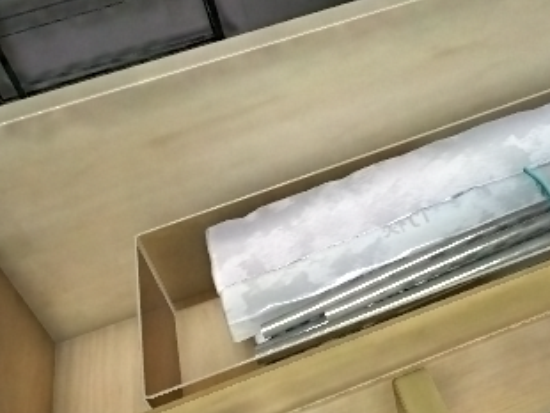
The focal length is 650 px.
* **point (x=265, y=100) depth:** 0.25 meters.
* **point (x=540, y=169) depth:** 0.24 meters.
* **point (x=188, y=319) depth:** 0.30 meters.
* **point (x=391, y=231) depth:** 0.24 meters.
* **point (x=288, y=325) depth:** 0.23 meters.
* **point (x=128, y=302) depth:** 0.30 meters.
